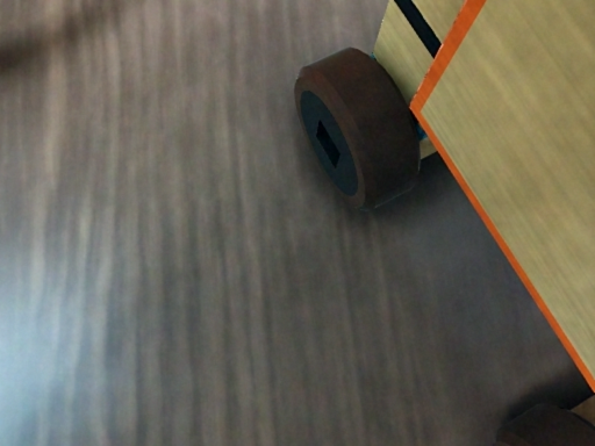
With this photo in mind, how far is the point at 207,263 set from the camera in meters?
0.178

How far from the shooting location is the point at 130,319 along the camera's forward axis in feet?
0.563

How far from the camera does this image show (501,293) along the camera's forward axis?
7.07 inches

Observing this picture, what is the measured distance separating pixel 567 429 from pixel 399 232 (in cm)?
8.1

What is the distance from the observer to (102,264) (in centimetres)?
17.6

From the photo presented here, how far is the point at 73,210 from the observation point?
0.593 ft

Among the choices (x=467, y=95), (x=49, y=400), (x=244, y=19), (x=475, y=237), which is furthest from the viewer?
(x=244, y=19)

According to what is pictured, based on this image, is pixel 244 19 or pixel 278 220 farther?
pixel 244 19

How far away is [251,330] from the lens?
0.566 feet

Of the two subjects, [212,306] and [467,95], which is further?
[212,306]

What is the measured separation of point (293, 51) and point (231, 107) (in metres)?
0.035

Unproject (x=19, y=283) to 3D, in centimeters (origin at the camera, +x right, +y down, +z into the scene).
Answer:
(-9.8, 2.2, 17.3)

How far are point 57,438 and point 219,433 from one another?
0.173ft

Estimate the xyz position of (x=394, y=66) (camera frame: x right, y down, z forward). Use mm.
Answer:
(29, -46, 144)

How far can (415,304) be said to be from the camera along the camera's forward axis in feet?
0.581

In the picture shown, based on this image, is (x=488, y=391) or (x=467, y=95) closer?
(x=467, y=95)

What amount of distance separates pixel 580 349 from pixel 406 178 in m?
0.071

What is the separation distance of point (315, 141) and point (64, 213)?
0.096m

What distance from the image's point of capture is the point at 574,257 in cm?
8.4

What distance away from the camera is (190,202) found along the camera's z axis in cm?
18.3

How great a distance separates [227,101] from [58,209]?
2.96 inches

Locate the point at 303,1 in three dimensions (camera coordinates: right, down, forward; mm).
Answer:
(3, -94, 208)

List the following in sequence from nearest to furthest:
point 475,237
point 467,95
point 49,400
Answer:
point 467,95 < point 49,400 < point 475,237
